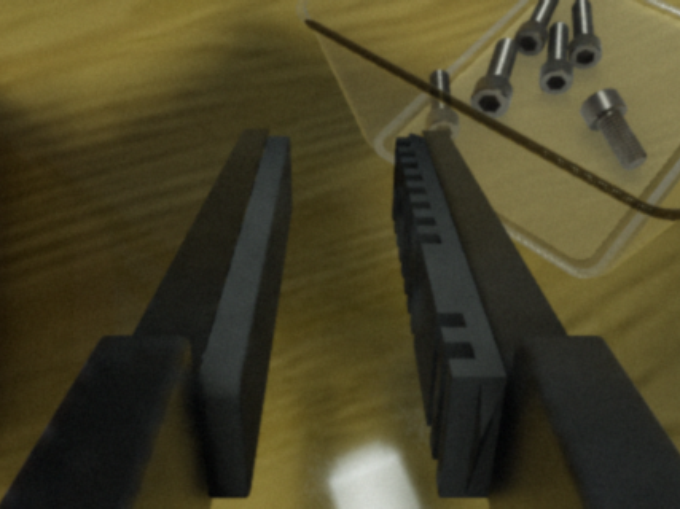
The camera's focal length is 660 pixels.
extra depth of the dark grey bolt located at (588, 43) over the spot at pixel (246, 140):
4.5 inches
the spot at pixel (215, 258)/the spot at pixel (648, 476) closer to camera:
the spot at pixel (648, 476)
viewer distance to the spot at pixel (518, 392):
1.7 inches
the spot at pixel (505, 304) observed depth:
2.1 inches
